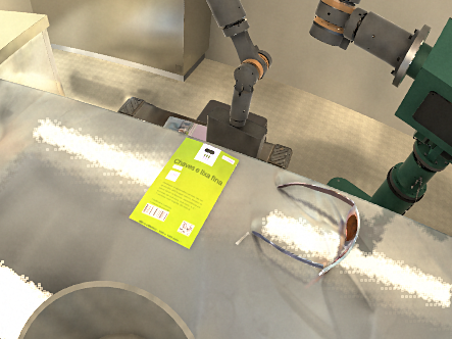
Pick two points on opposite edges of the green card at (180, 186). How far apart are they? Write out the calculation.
Actual span ~ 11.2 cm
Opposite edges: (158, 174), (213, 205)
Apparent span = sqrt((213 - 158)**2 + (205 - 174)**2) = 63 px
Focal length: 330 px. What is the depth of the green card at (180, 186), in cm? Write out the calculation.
Distance from the camera = focal length * actual span / apparent span = 330 * 11.2 / 63 = 58.7 cm
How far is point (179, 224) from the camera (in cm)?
52.7
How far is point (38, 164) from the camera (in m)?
0.548
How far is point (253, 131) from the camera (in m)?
0.751
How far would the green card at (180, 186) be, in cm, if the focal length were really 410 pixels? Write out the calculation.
Distance from the camera = focal length * actual span / apparent span = 410 * 11.2 / 63 = 72.9 cm
